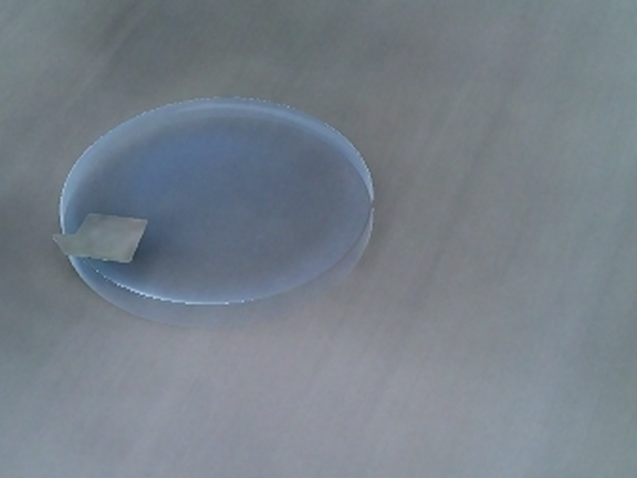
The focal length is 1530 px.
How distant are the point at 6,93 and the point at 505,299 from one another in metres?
0.191

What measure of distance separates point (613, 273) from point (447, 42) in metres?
0.124

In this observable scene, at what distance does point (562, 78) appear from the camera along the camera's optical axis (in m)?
0.528

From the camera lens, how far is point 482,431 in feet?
1.368

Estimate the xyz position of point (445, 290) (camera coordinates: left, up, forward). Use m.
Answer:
(-0.038, -0.015, 0.456)

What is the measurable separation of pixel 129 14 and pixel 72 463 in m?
0.206

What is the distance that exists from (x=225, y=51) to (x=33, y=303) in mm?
133

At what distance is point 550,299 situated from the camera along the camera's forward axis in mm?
452

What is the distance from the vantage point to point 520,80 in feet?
1.732

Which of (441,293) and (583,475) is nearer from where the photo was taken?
(583,475)

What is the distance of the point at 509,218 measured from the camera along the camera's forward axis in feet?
1.568

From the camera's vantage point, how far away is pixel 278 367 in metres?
0.434

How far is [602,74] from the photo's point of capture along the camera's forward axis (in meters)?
0.530

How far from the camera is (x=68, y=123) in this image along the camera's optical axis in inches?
20.26

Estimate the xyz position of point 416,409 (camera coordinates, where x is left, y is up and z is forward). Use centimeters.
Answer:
(-2.7, -4.7, 42.3)

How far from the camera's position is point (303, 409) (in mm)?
423

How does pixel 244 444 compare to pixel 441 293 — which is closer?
pixel 244 444

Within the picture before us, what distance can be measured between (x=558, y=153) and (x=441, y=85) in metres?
0.051

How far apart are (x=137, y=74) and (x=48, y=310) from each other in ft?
0.376

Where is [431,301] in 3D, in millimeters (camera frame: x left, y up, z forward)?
(-33, -18, 452)
